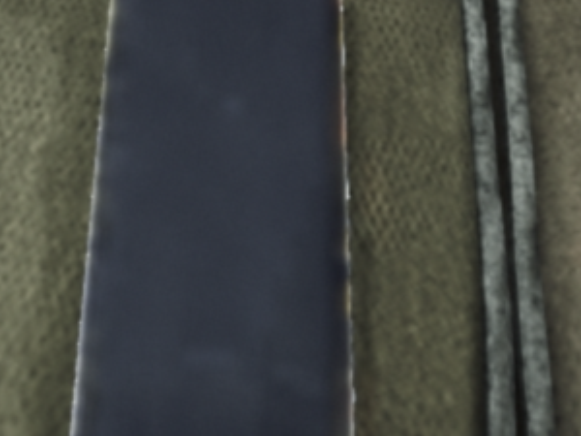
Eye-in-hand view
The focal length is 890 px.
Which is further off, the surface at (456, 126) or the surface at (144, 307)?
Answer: the surface at (456, 126)
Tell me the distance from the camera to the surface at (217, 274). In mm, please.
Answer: 157 millimetres
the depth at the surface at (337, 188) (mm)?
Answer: 167 millimetres
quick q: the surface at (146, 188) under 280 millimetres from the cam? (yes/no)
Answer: yes
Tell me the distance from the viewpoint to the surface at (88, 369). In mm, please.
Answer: 149 millimetres
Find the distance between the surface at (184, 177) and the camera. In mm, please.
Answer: 163 millimetres
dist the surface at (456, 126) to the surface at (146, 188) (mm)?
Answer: 109 millimetres
